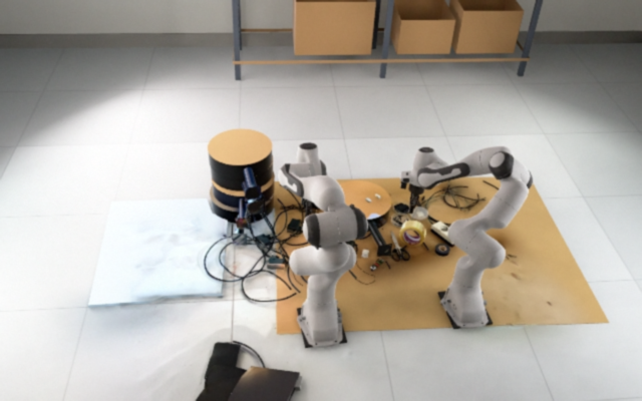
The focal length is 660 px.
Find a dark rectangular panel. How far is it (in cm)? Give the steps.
Pixel: (239, 384)
Opposite edges: (205, 370), (292, 370)
Apparent span = 292 - 205 = 87 px
Real span ≈ 32.8 cm
Distance from the camera = focal length · real span / apparent span = 660 · 32.8 / 87 = 248.8 cm
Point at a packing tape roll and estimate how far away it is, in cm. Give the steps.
Pixel: (413, 225)
Opposite edges: (408, 245), (417, 220)
Apparent span = √((417 - 408)² + (245 - 220)²) = 27 px
Real span ≈ 12.8 cm
Distance from the camera = focal length · real span / apparent span = 660 · 12.8 / 27 = 312.9 cm
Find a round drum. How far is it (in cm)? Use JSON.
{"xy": [242, 224], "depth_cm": 298.0}
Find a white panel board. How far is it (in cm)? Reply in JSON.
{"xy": [180, 233], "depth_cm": 308.0}
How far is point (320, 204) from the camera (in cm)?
222.0
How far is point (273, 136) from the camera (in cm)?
377.0
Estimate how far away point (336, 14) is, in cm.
411.2
